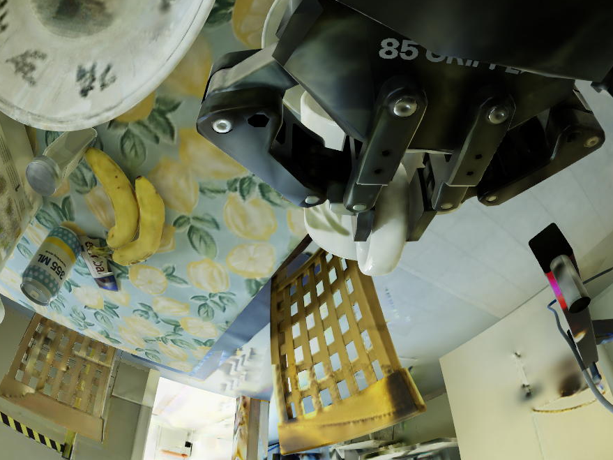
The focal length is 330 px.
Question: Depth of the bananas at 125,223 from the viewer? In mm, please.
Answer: 388 millimetres

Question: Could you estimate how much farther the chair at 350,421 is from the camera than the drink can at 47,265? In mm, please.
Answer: 210 millimetres

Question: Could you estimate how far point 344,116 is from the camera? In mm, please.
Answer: 85 millimetres

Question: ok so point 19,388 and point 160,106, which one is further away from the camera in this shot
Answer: point 19,388

